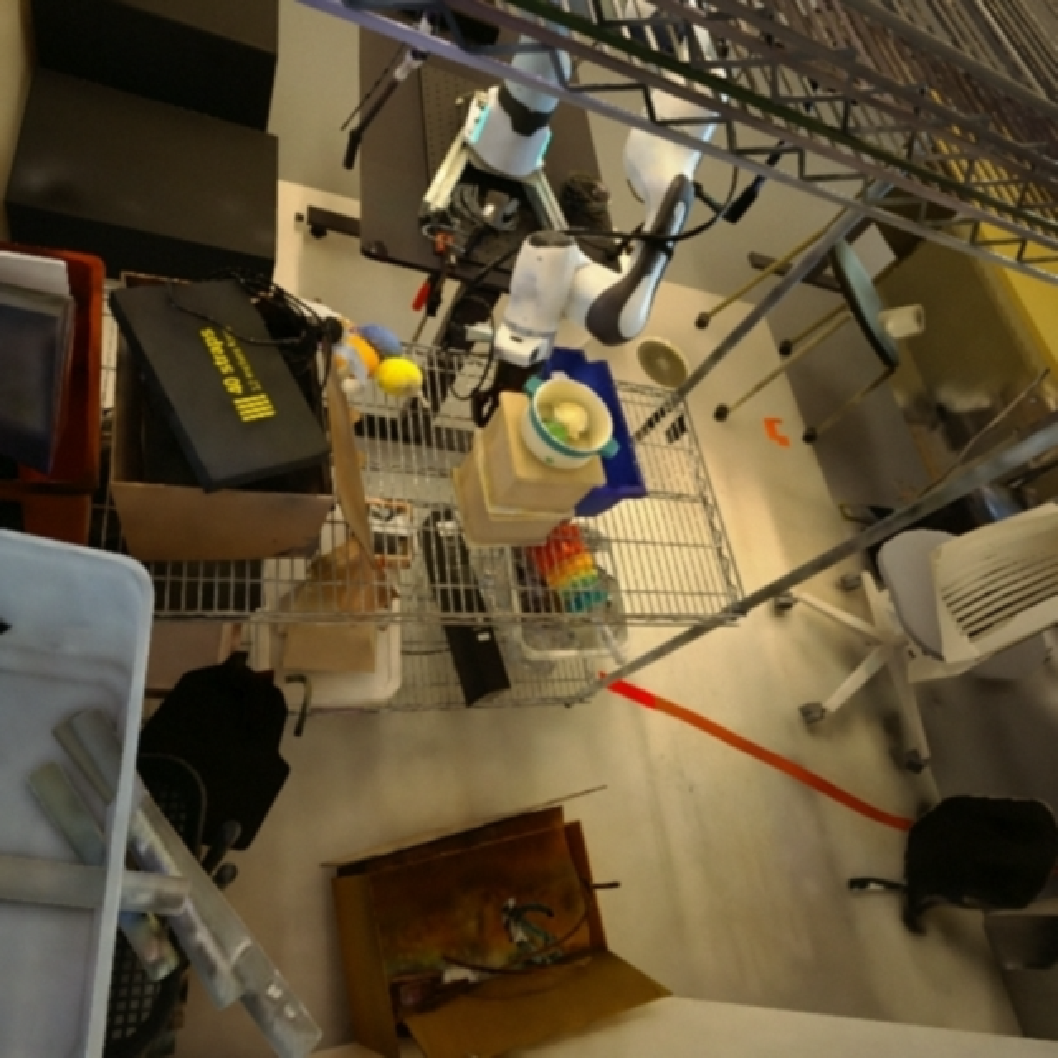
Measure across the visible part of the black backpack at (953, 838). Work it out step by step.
Real size ≈ 31.1 cm
Edge pixels: (953, 795), (953, 907)
Size in pixels = 907 - 795 = 112 px
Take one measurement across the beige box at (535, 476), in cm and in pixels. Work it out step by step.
Real size ≈ 19.7 cm
Edge pixels: (478, 429), (573, 507)
Size in pixels = √((573 - 478)² + (507 - 429)²) = 123 px
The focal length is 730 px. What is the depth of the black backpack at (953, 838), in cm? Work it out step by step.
Distance from the camera = focal length × real size / size in pixels = 730 × 31.1 / 112 = 202.7 cm
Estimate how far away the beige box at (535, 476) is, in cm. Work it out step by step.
Distance from the camera = focal length × real size / size in pixels = 730 × 19.7 / 123 = 116.9 cm
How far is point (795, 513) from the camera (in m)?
2.74
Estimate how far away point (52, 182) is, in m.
1.77
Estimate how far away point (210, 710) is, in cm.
124.3
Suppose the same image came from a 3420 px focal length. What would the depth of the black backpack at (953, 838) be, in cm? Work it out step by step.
Distance from the camera = focal length × real size / size in pixels = 3420 × 31.1 / 112 = 949.7 cm
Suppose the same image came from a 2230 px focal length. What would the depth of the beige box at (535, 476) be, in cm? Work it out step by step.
Distance from the camera = focal length × real size / size in pixels = 2230 × 19.7 / 123 = 357.2 cm
